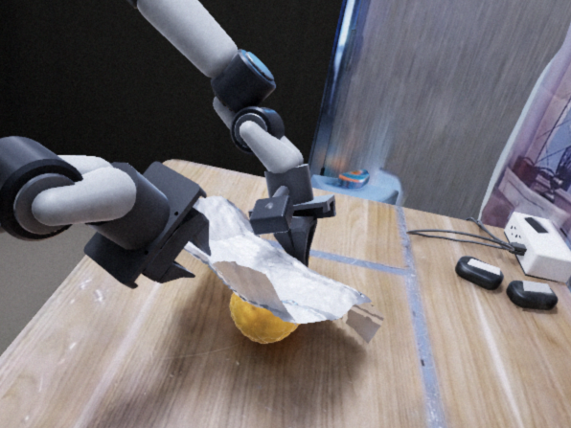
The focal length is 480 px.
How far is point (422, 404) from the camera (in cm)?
54.3
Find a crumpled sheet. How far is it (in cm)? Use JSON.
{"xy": [258, 266], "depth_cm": 55.2}
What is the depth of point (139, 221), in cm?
37.4
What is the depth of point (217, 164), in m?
2.229
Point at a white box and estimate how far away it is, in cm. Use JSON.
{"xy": [547, 265], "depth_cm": 78.9}
